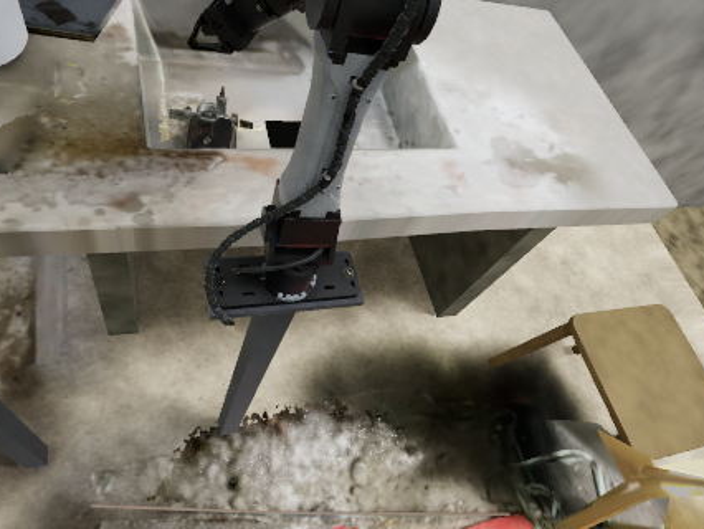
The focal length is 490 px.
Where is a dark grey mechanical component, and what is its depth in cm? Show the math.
Pixel: (223, 129)
Opposite edges: (181, 137), (236, 114)
Apparent span = sqrt((236 - 181)**2 + (137 - 114)**2) = 60 px
Real span ~ 11.5 cm
Distance = focal length * real span / apparent span = 490 * 11.5 / 60 = 93.9 cm
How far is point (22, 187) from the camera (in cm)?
64.0
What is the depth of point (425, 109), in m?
1.020
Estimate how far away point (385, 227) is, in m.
0.814
